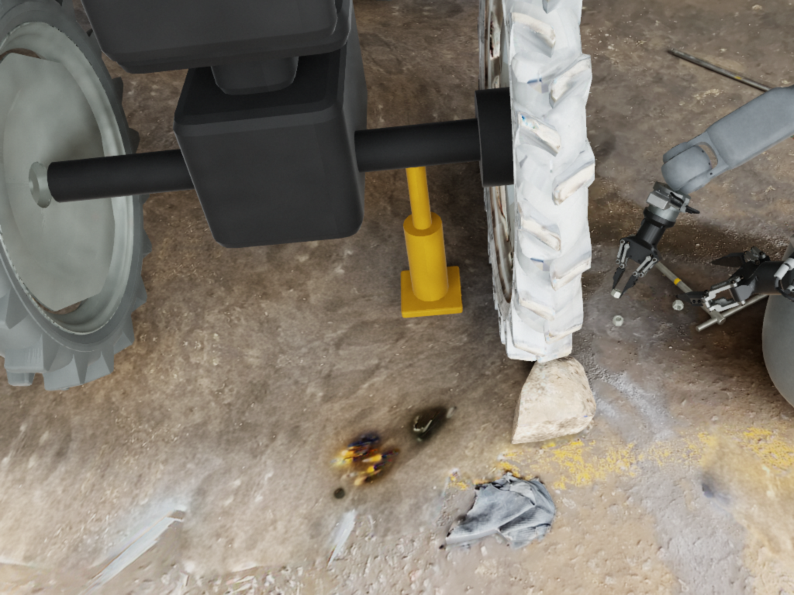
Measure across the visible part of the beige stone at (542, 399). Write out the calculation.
True span ≈ 15.0 cm
Opposite edges: (516, 404), (591, 391)
Apparent span = √((591 − 516)² + (404 − 391)²) = 76 px
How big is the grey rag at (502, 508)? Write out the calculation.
True span ≈ 16.7 cm
Opposite edges: (463, 510), (554, 507)
Apparent span = √((554 − 463)² + (510 − 507)²) = 91 px
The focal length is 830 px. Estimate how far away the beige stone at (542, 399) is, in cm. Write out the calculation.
Distance from the camera = focal length × true span / apparent span = 830 × 15.0 / 76 = 163.8 cm
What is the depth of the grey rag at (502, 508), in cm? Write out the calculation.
Distance from the camera = focal length × true span / apparent span = 830 × 16.7 / 91 = 152.3 cm
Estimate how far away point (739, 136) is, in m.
1.617
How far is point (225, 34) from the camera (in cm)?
123.8
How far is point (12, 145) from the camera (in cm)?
160.3
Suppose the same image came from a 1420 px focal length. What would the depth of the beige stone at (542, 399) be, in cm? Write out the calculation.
Distance from the camera = focal length × true span / apparent span = 1420 × 15.0 / 76 = 280.3 cm
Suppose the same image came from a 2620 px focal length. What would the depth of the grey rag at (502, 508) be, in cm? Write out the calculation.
Distance from the camera = focal length × true span / apparent span = 2620 × 16.7 / 91 = 480.8 cm
